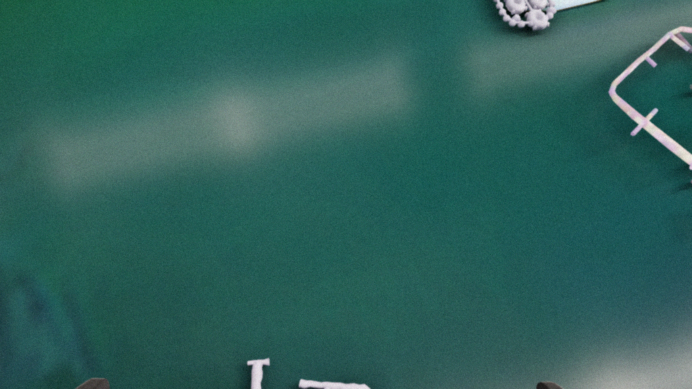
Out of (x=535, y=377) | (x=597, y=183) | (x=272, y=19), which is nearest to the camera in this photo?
(x=535, y=377)

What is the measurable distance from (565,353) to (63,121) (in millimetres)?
168

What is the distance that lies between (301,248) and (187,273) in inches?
1.31

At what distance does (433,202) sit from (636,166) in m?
0.068

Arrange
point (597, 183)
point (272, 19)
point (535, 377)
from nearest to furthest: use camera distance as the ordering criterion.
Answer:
point (535, 377)
point (597, 183)
point (272, 19)

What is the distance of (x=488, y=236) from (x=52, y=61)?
0.156 metres

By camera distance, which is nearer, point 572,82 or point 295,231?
point 295,231

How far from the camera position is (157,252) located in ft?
0.532

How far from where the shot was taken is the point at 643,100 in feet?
0.632

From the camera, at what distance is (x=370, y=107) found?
0.188 m

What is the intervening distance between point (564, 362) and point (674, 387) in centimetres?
2.9

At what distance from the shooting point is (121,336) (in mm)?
151

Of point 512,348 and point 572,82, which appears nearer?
point 512,348

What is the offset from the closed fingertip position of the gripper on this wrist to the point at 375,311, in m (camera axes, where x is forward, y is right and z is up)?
(0.051, 0.012, 0.007)

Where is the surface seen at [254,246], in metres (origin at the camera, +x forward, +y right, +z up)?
(0.164, -0.027, -0.015)

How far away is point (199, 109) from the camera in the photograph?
0.185m

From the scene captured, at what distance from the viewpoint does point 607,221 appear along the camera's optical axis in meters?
0.171

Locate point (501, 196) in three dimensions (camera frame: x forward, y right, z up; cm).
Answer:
(17.4, 4.8, -0.1)

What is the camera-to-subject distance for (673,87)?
19.6 cm

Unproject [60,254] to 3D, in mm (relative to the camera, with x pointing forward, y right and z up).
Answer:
(161, -82, -17)

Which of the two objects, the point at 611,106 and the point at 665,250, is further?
the point at 611,106

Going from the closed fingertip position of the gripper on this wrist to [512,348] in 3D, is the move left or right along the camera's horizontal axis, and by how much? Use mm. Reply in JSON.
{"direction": "right", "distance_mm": 49}

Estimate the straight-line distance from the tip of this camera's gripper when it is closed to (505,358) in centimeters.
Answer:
6.6

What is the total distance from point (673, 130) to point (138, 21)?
0.189 m

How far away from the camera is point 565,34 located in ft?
0.672

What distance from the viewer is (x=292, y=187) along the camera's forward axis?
173mm
